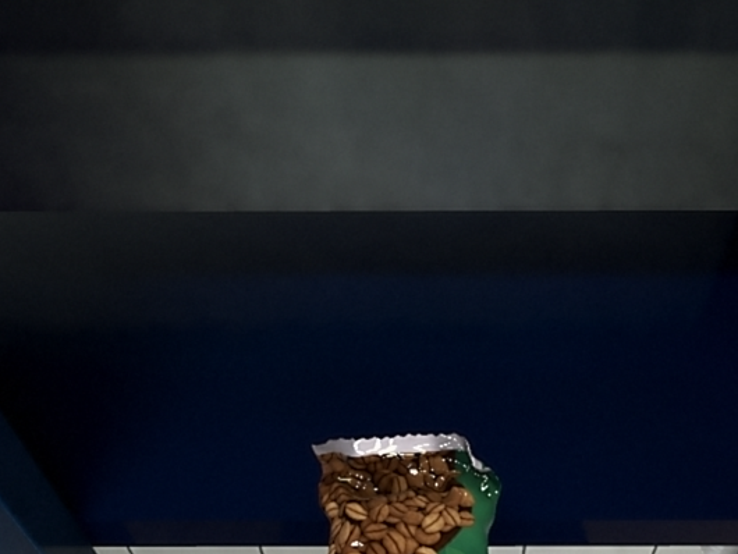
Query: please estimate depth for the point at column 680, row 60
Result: Approximately 0.417 m
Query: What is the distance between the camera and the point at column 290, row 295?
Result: Approximately 0.372 m
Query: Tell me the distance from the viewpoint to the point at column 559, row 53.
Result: Approximately 0.426 m
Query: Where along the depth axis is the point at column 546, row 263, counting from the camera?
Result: Approximately 0.391 m
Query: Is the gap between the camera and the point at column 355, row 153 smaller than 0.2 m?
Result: No
